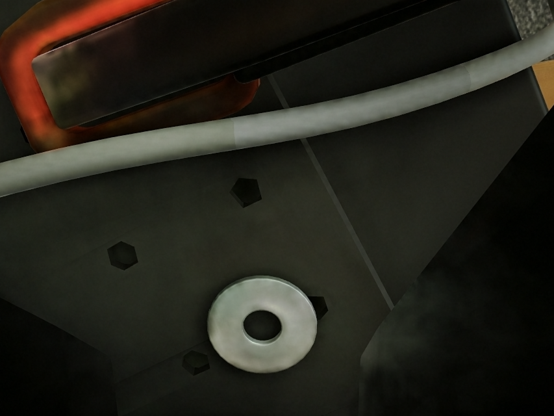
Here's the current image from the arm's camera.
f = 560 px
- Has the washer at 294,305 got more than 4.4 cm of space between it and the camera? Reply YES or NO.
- YES
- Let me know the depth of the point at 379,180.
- Roughly 10.8 cm
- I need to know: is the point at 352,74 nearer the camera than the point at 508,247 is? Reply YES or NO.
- NO
